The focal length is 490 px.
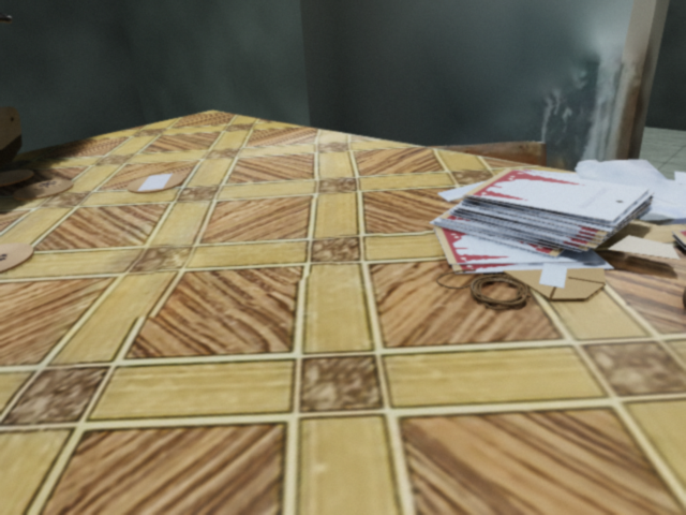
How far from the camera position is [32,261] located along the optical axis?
351mm

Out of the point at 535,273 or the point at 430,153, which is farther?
the point at 430,153

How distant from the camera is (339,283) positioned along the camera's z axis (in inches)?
11.65

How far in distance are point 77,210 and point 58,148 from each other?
0.895ft

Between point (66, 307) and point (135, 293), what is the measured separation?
39 millimetres

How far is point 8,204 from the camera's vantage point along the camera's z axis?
1.519ft

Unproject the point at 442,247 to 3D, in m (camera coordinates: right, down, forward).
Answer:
(0.065, -0.007, 0.323)

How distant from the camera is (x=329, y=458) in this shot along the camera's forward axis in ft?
0.604

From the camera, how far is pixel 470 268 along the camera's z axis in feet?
0.978

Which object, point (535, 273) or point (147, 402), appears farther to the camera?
point (535, 273)

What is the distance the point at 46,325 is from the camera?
276 mm

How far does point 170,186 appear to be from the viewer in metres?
0.472

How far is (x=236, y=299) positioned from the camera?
0.943ft

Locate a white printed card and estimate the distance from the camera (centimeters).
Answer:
(605, 222), 28.7 centimeters

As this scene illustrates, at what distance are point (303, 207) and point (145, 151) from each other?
30.0 centimetres

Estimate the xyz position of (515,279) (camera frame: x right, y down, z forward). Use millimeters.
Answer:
(98, 13, 280)

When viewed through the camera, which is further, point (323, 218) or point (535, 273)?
point (323, 218)

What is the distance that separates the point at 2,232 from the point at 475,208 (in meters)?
0.375
